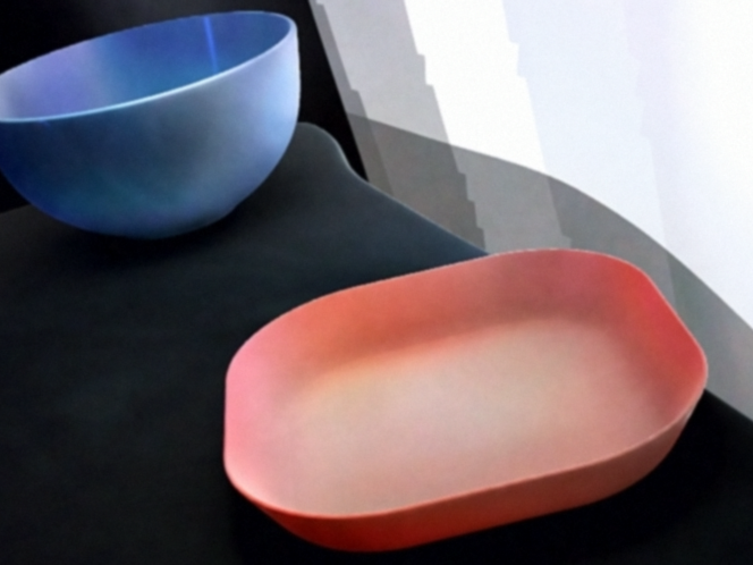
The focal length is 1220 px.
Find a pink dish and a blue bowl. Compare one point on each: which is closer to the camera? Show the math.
Pink dish: at (377, 446), depth ≈ 35.8 cm
Blue bowl: at (98, 114), depth ≈ 47.9 cm
Depths: 35.8 < 47.9
Answer: pink dish
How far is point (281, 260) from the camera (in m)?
0.503
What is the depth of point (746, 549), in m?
0.292
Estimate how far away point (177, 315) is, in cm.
47.4
